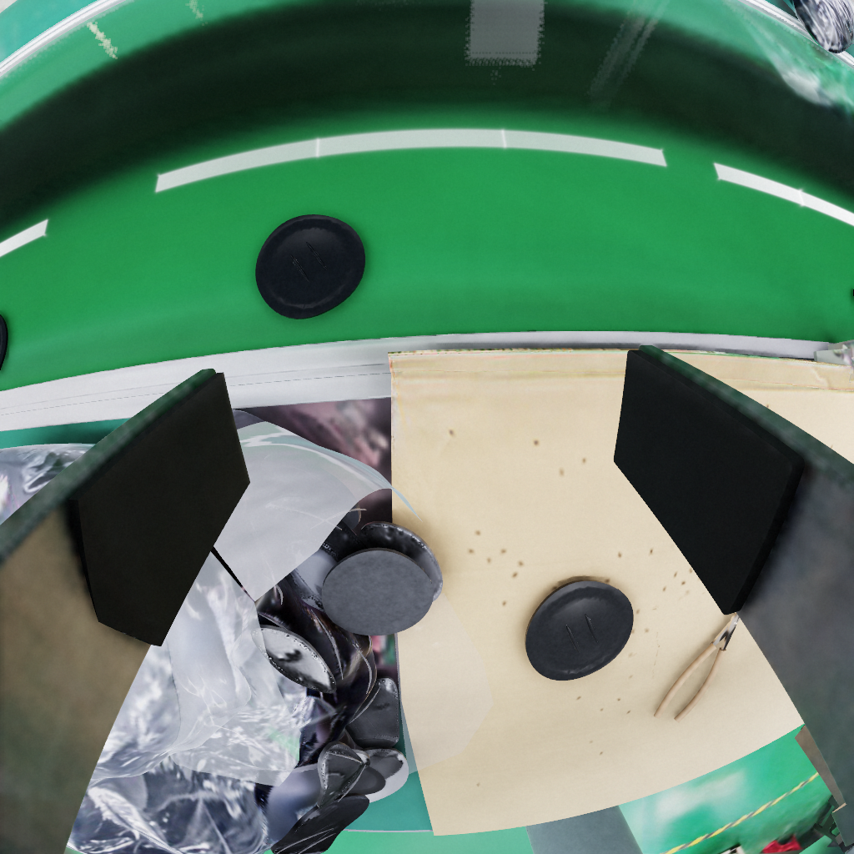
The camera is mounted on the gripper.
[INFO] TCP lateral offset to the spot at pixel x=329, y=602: 6 centimeters to the left.
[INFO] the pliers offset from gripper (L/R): 26 centimeters to the right.
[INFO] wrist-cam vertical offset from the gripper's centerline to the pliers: 22 centimeters down.
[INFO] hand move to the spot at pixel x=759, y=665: 32 centimeters to the right, 29 centimeters down, 6 centimeters forward.
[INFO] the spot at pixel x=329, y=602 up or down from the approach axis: Down.
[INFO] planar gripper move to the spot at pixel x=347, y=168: 6 centimeters to the left, 10 centimeters up.
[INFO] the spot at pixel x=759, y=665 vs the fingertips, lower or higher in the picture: Lower.
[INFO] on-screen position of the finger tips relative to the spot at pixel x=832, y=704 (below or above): Above.
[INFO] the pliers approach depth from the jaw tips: 8 centimeters.
